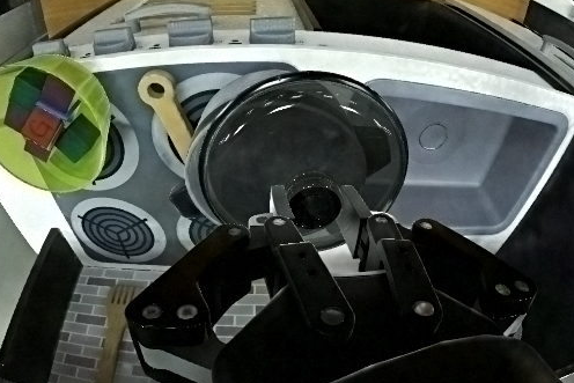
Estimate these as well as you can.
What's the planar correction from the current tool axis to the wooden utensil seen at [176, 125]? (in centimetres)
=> left 8.8, then up 2.3
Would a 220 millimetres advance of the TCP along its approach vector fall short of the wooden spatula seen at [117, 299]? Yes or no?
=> no
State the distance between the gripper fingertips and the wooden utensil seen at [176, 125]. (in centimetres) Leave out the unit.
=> 13.1
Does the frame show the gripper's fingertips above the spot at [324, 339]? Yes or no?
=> yes
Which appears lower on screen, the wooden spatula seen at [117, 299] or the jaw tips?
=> the wooden spatula seen at [117, 299]
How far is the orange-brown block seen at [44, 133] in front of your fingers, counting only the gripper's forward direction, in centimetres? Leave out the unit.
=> 6.1
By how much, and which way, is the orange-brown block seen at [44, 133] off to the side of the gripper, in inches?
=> left 7.3
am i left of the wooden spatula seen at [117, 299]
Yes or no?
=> no
